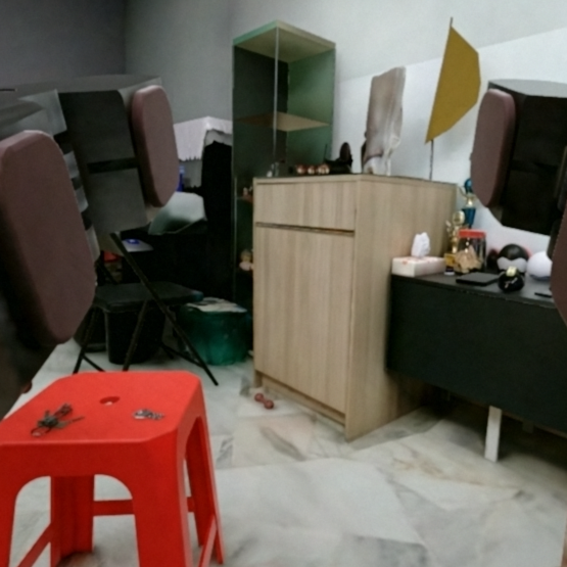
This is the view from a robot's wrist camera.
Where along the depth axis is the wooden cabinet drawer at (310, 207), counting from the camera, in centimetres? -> 158.4 cm.
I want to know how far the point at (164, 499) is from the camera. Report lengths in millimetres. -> 711 mm.
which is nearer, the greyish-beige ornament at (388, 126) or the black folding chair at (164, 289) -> The greyish-beige ornament.
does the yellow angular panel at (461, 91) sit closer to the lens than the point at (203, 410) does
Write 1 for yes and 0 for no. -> 0
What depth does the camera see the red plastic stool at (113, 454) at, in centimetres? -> 70.3 cm.
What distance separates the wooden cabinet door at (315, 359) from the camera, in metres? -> 1.623 m.
